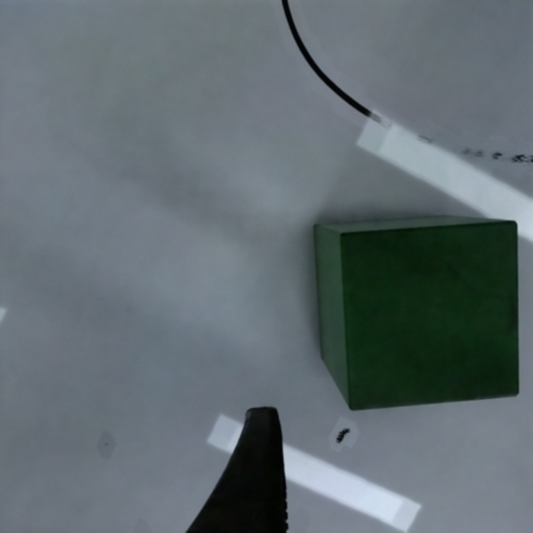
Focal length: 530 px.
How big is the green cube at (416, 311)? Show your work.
Real size ≈ 6.2 cm
Edge pixels: (318, 317), (518, 305)
Size in the image = √((518 − 318)² + (317 − 305)²) = 200 px
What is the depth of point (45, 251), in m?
0.189
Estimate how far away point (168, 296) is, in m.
0.193
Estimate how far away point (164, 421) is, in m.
0.200
